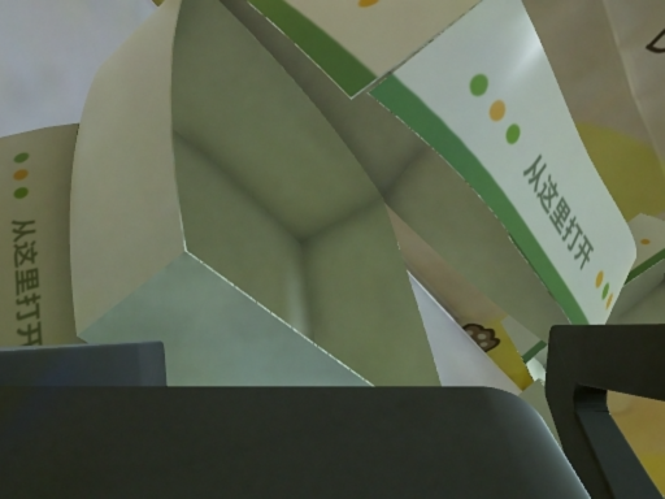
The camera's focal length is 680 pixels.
The range from the camera to the spot at (79,309) is 0.144 metres.
The range from the camera to the spot at (131,13) is 0.430 metres.
The range from the camera to the spot at (207,111) is 0.224 metres.
The range from the camera to the spot at (278,200) is 0.257 metres.
The range from the camera to the spot at (346,467) is 0.041 metres.
The range from the camera to the spot at (212,261) is 0.205 metres.
Relative to the camera, the spot at (35,55) sits at a depth of 0.317 metres.
